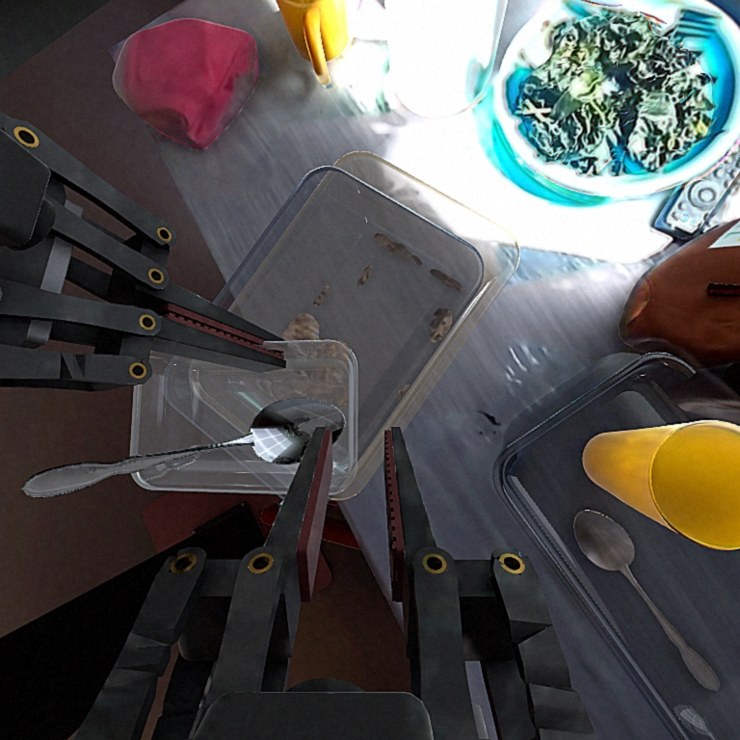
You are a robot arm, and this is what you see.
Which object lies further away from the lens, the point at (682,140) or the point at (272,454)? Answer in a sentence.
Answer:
The point at (682,140) sits farther back.
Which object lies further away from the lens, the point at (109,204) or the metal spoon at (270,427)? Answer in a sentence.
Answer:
The metal spoon at (270,427) sits farther back.
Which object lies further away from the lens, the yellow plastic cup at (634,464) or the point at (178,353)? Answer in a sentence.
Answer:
The yellow plastic cup at (634,464) sits farther back.
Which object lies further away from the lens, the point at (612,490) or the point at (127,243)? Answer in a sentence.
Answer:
The point at (612,490) sits farther back.
